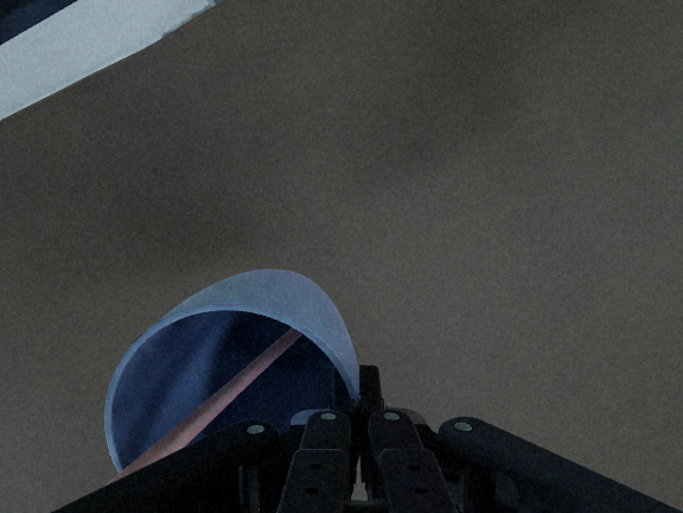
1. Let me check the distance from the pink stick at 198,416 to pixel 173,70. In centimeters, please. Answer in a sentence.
I get 24.3 cm.
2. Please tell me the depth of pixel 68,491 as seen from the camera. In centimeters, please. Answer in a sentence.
That's 43.4 cm.
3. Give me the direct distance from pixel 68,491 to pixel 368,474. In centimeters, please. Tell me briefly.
Close to 38.4 cm.
